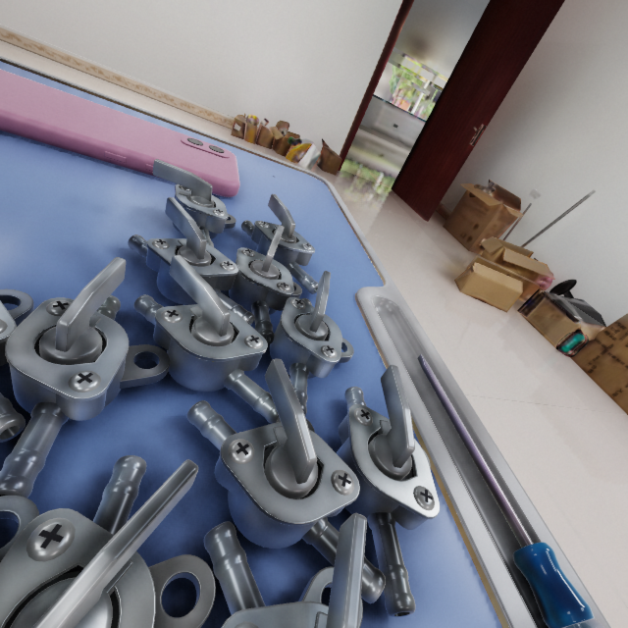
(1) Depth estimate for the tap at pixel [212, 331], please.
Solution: It's roughly 9.1 cm from the lens.
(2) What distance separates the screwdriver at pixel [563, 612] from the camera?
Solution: Roughly 8.1 cm from the viewpoint.
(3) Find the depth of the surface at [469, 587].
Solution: Its depth is about 8.2 cm.
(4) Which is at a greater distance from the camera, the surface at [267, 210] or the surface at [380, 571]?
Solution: The surface at [267, 210] is more distant.
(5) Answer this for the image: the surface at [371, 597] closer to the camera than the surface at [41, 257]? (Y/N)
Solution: Y
